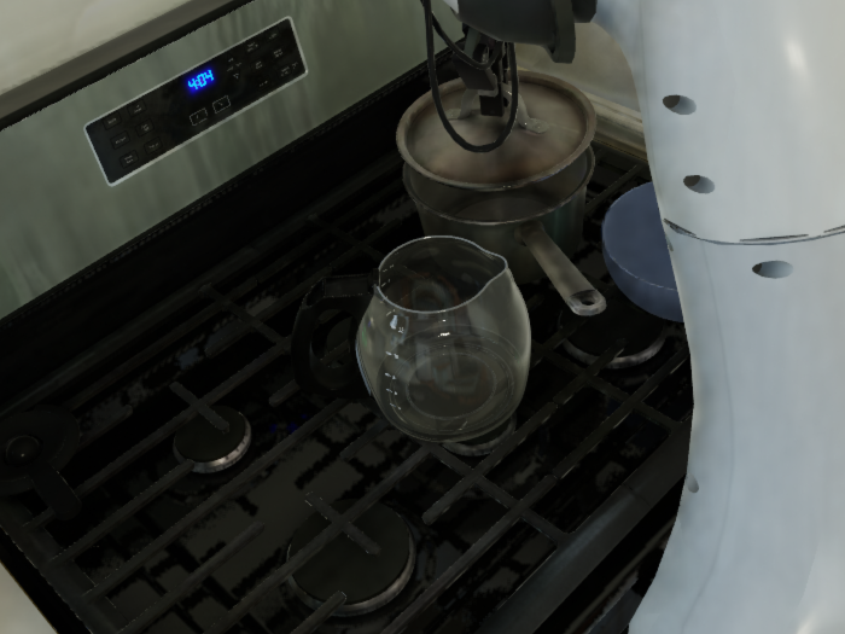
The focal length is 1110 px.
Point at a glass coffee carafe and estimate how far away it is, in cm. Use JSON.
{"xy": [460, 352], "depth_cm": 89.5}
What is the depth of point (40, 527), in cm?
95.2
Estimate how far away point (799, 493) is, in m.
0.418
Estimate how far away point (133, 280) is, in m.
1.166
